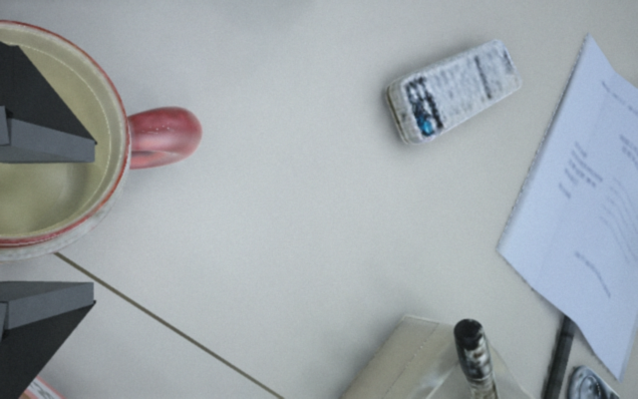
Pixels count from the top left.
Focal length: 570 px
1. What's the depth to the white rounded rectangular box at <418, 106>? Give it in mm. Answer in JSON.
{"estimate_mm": 410}
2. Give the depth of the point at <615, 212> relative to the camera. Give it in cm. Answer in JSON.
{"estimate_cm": 57.0}
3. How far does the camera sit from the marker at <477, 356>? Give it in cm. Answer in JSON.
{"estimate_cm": 32.6}
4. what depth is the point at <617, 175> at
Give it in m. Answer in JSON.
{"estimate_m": 0.582}
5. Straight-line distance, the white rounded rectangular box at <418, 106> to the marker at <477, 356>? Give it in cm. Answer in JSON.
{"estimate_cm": 18.0}
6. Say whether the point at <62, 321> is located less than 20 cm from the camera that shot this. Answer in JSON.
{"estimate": true}
